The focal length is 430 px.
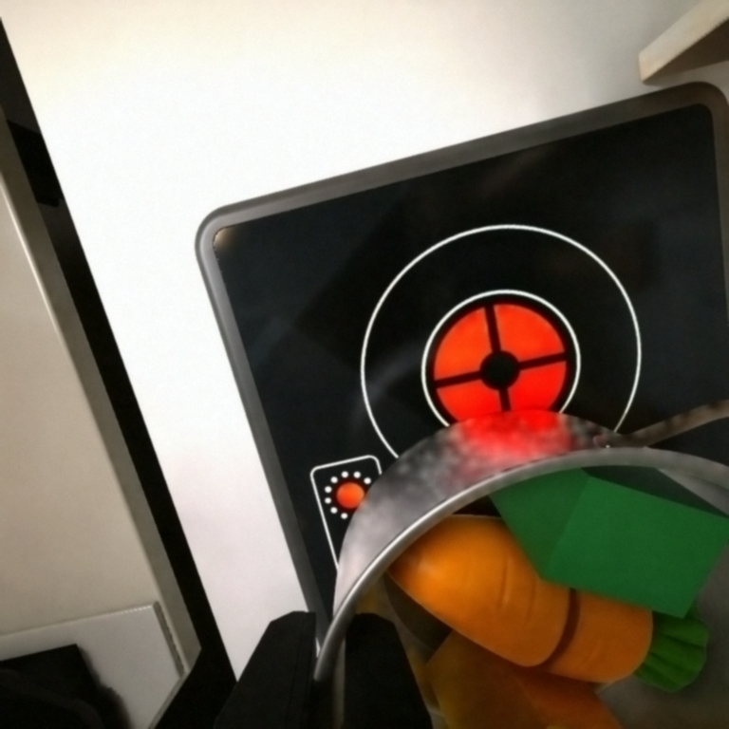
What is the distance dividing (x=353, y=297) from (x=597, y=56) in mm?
118

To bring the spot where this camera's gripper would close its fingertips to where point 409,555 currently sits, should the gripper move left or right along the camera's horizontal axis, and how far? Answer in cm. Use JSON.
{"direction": "right", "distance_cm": 2.0}

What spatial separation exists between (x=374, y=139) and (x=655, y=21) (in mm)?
102

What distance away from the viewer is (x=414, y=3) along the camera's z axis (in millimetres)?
144

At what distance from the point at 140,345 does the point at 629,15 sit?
0.211 metres

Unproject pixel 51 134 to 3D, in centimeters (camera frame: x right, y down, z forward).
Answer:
(-11.2, -8.2, 15.3)

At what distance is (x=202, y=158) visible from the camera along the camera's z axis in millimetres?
154

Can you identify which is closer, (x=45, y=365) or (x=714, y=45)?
(x=714, y=45)

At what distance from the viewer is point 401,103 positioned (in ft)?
0.493

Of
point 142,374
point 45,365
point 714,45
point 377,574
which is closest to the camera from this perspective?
point 377,574

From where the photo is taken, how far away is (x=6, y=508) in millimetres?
318

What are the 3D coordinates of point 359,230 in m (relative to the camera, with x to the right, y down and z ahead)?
(-0.002, -0.049, 0.155)

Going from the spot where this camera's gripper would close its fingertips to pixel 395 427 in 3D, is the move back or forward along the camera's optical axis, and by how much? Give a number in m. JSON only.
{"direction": "forward", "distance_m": 0.060}

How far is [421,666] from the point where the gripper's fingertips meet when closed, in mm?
58

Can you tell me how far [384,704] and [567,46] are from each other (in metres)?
0.197

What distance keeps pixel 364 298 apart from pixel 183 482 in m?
0.108

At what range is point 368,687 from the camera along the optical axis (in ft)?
0.282

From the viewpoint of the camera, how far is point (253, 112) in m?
0.151

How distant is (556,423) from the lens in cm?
11.0

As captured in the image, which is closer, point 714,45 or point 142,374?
point 714,45

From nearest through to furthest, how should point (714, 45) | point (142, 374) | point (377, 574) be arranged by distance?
point (377, 574) < point (714, 45) < point (142, 374)

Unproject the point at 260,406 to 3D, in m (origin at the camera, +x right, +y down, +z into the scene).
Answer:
(-0.041, 0.017, 0.169)

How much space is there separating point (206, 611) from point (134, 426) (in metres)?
0.393

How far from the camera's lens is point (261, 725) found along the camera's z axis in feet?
0.254

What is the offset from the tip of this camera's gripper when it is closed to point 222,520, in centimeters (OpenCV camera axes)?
(-5.3, -0.6, 7.2)

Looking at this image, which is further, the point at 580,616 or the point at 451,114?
the point at 451,114

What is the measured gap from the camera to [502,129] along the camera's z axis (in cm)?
15.2
